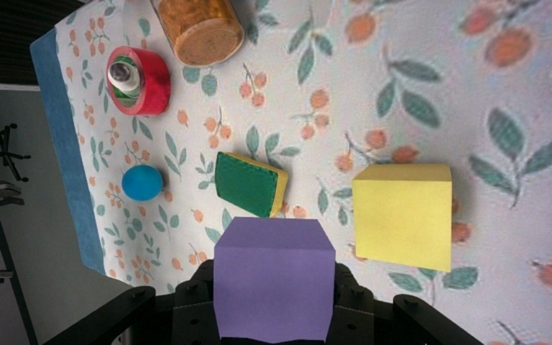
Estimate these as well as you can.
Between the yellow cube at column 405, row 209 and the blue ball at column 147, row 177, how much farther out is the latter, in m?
0.227 m
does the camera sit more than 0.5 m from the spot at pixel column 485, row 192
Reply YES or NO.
NO
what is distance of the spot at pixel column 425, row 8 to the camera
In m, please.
0.227 m
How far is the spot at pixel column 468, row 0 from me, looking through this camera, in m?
0.212 m
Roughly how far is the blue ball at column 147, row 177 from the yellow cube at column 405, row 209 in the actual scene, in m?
0.384 m
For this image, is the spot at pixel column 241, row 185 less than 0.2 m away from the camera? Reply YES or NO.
NO
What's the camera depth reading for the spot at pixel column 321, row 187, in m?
0.314 m
